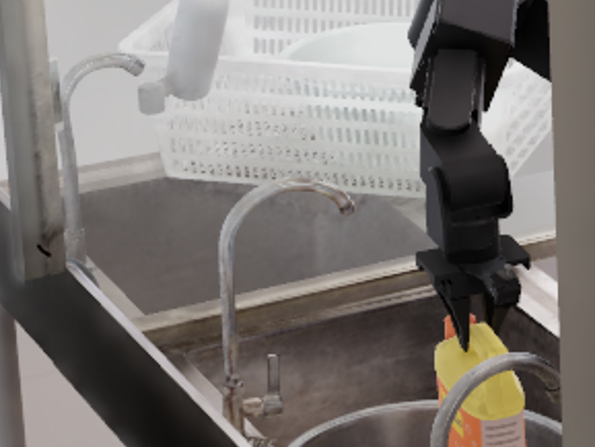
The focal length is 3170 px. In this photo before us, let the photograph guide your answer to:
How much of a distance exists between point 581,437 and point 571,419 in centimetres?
1.9

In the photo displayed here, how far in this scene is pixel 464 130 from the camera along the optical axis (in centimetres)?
313.8

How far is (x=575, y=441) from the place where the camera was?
2.59 metres

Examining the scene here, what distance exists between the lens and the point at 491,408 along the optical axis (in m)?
3.14

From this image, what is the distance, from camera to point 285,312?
3815mm

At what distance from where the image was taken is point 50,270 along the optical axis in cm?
366.2

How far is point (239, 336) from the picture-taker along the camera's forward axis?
3794mm

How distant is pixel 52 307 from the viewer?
3.75m

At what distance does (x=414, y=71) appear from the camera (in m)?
3.29

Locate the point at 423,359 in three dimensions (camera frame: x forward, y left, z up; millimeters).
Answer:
(3898, -154, -167)

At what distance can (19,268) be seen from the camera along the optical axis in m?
3.67

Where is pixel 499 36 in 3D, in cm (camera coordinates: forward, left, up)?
(324.7, -20.7, 19.2)

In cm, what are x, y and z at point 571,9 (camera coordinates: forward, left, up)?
(244.0, -21.1, 16.5)
